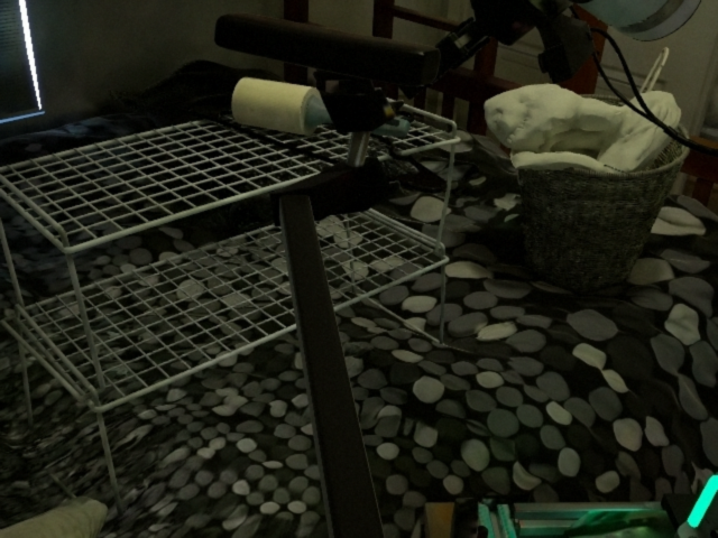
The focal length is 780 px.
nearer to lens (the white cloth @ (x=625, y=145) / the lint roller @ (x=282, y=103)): the lint roller
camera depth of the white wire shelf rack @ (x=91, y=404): 82 centimeters
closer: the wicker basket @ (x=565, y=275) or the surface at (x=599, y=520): the surface at (x=599, y=520)
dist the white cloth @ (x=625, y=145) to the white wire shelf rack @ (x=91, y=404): 87 centimeters
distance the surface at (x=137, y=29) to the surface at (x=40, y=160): 133 centimeters
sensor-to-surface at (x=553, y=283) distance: 140 centimeters
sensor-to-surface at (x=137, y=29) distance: 213 centimeters
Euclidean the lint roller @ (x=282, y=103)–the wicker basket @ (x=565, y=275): 64 centimeters
